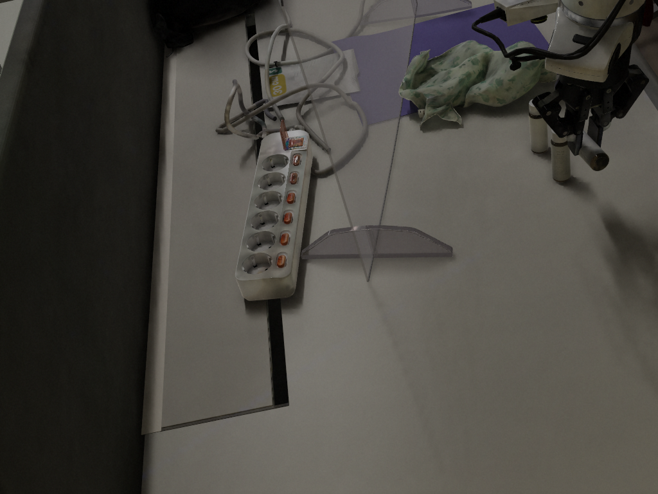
(1) At what distance from the camera does the surface at (x=139, y=461) appear? A rough figure will do.
Solution: Maybe 1.11 m.
(2) When you look at this picture and think about how far things are from the camera, which would you say is nearer, the coiled cable at (x=252, y=114) or the white power strip at (x=255, y=270)?
Solution: Should be the white power strip.
(3) Judging by depth only, is the small cylindrical container at (x=588, y=146) nearer to the viewer than the green cloth at (x=451, y=88)? (Y/N)
Solution: Y.
(4) What's the camera's distance to the surface at (x=82, y=222)? A rough figure will do.
Solution: The camera is 1.06 m from the surface at (x=82, y=222).
(5) How far from the transparent panel at (x=366, y=101) is the surface at (x=80, y=225)? A rough figure will do.
Solution: It's about 0.43 m.
(6) Estimate the distance between the camera and the transparent panel at (x=366, y=101). A rough figure will do.
Solution: The camera is 1.28 m from the transparent panel at (x=366, y=101).
(7) Can you see whether the surface at (x=225, y=485) or the surface at (x=44, y=278) is farther from the camera?
Solution: The surface at (x=225, y=485) is more distant.
